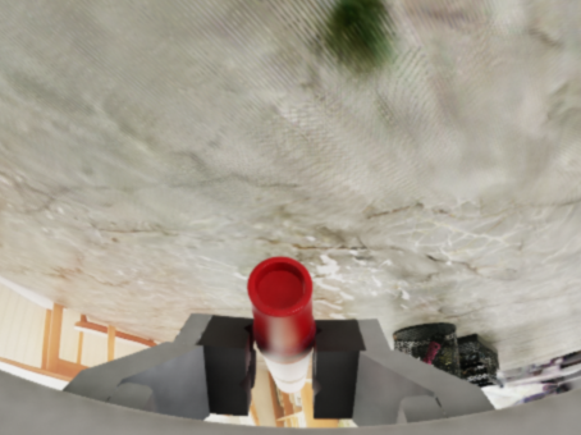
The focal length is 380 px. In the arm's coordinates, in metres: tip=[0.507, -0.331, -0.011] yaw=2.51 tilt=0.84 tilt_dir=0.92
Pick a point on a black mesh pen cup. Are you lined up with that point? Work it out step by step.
Black mesh pen cup: at (416, 328)
Going straight down, the gripper lands at: (286, 312)
Error right in the image ≈ 0.139 m
Error up in the image ≈ -0.338 m
Image right, in the arm's axes = (cos(yaw), sin(yaw)) = (cos(2.51), sin(2.51)) = (-0.807, 0.590)
Image up, in the arm's axes = (-sin(yaw), cos(yaw)) = (-0.590, -0.807)
Move = error right * image right + error up * image up = 0.139 * (-0.807, 0.590) + (-0.338) * (-0.590, -0.807) = (0.087, 0.355) m
Goal = tip + move = (0.507, -0.331) + (0.087, 0.355) = (0.594, 0.024) m
Length of the move = sqrt(0.087^2 + 0.355^2) = 0.366 m
Lined up (within 0.02 m)? 0.366 >= 0.02, so no
